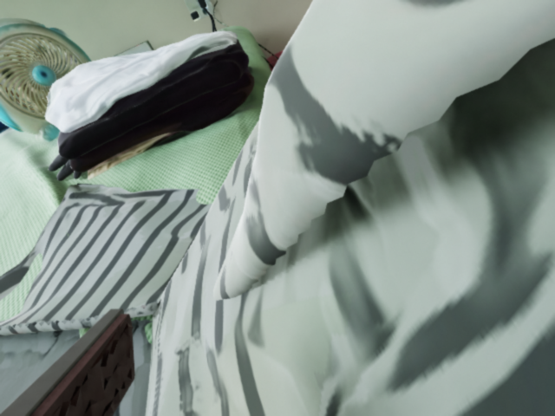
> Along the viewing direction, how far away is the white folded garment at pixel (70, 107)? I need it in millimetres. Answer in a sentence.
In camera coordinates, the white folded garment at pixel (70, 107) has a depth of 559 mm.
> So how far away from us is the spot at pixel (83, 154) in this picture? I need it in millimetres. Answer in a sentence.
The spot at pixel (83, 154) appears at a camera distance of 579 mm.
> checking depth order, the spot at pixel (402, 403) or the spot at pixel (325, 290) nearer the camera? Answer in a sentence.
In the depth comparison of the spot at pixel (402, 403) and the spot at pixel (325, 290), the closer one is the spot at pixel (402, 403).
